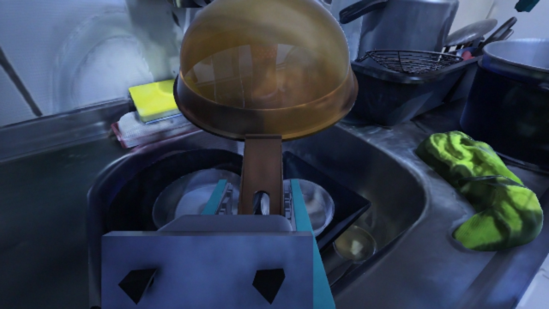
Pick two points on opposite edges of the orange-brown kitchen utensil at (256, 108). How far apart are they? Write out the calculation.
Real size ≈ 15.2 cm
Endpoints: (178, 108), (351, 108)
Size in pixels = 351 − 178 = 173 px
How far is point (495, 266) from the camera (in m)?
0.23
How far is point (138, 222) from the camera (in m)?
0.35
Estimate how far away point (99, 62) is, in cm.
38.4
